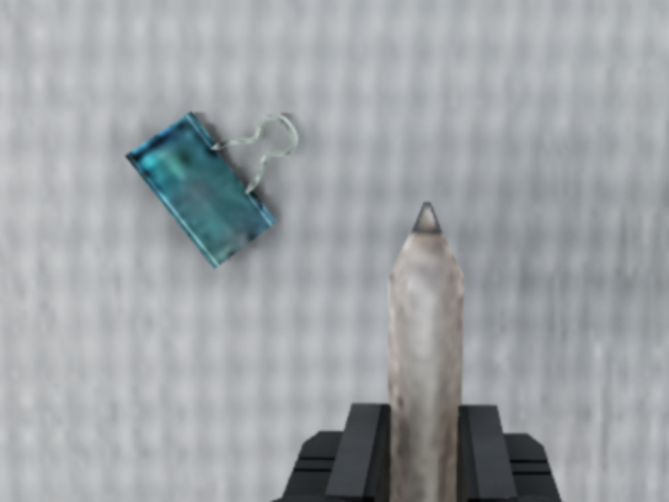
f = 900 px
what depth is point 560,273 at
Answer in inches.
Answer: 8.8 in
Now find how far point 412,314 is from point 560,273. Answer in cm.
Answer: 9.3 cm
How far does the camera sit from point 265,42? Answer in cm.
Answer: 21.9 cm
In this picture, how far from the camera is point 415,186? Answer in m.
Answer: 0.223 m
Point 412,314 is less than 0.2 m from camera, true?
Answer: yep
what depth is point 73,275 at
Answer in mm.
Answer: 237 mm
